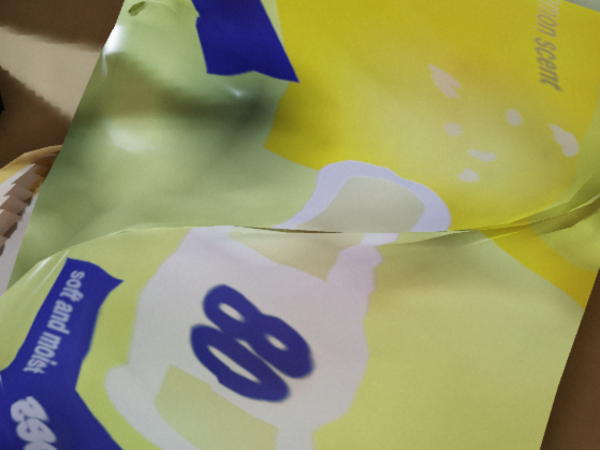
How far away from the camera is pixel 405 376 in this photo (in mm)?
569

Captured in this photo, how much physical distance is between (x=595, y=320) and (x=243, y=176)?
0.092 m

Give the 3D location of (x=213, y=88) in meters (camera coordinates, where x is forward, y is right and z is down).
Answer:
(0.622, -0.020, -0.032)

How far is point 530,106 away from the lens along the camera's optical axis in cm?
61.4

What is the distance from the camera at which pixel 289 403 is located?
55.9cm

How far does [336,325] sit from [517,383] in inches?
1.62

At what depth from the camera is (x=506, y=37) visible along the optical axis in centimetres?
62.2

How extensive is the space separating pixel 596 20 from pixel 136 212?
4.62 inches

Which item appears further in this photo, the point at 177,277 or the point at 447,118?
the point at 447,118

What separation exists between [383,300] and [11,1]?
0.554 ft

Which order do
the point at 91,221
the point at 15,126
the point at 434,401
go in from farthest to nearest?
the point at 15,126 → the point at 91,221 → the point at 434,401

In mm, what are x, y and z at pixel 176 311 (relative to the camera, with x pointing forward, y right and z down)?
(566, -26, 18)

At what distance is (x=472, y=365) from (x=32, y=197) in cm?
11.9

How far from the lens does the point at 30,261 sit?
0.597 meters

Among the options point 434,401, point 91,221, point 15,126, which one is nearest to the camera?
point 434,401

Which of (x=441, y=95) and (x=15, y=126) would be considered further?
(x=15, y=126)

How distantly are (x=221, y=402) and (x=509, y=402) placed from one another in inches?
2.50

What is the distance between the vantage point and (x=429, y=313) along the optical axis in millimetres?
578

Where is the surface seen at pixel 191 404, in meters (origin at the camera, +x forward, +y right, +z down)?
(0.555, -0.023, 0.037)

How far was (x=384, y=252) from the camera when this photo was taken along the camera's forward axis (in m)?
0.583

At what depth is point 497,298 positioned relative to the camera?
0.584m

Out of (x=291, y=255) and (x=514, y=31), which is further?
(x=514, y=31)

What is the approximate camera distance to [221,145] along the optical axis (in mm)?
614
